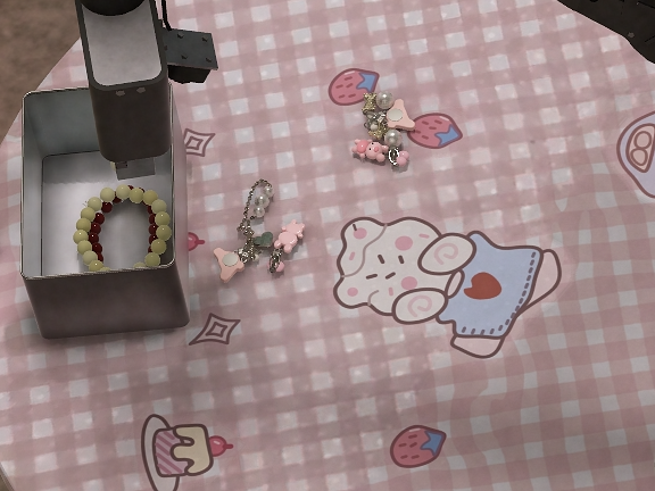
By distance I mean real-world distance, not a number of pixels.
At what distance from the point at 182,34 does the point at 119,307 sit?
18.2 cm

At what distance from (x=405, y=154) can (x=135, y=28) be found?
277mm

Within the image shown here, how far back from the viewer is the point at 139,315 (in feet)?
6.744

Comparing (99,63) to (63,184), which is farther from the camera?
(63,184)

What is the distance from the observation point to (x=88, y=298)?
2.038 m

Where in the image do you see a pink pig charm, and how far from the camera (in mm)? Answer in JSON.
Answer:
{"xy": [396, 158], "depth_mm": 2119}

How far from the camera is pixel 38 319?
6.751ft

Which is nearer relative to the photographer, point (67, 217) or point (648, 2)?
point (648, 2)

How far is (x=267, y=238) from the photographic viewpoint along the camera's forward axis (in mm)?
2094

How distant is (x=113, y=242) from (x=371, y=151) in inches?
6.88

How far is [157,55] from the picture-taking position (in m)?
1.893

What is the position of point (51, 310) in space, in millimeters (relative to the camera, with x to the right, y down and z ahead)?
(-170, 40, 2048)

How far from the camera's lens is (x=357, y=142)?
2.132 meters

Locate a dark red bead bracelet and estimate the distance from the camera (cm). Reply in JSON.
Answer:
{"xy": [93, 240], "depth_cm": 210.2}

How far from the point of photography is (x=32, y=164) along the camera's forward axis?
211.1 cm

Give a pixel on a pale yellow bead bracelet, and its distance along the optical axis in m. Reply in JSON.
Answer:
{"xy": [166, 231], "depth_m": 2.092}

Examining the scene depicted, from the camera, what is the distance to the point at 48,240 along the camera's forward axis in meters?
2.118

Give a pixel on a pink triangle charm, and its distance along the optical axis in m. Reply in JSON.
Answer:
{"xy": [229, 259], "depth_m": 2.089}

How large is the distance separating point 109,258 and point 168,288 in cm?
8.5

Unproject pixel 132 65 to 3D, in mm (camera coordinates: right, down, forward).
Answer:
(-111, -103, 1889)

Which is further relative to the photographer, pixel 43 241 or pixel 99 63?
pixel 43 241
